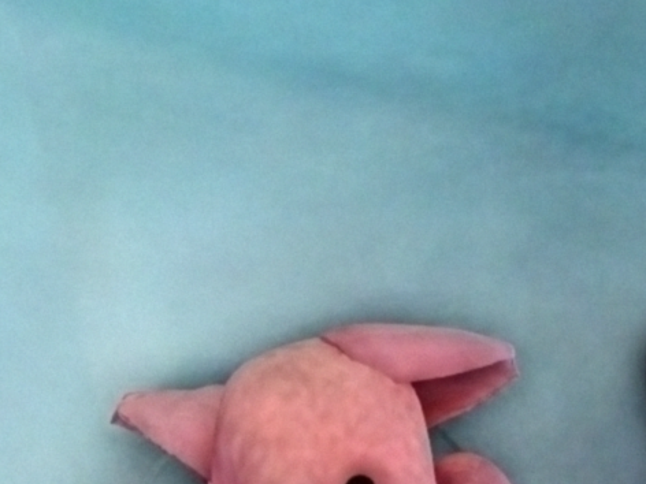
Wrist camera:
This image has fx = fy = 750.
nearer the camera, the point at [159, 70] or the point at [214, 402] ... the point at [214, 402]
the point at [92, 321] distance to camera ... 11.7 cm
camera depth of the point at [520, 73] ... 12.7 cm
the point at [158, 378] depth estimate ... 11.5 cm
the point at [158, 378] → the point at [214, 402] length ... 2.0 cm
the point at [129, 331] depth from viewpoint ... 11.7 cm
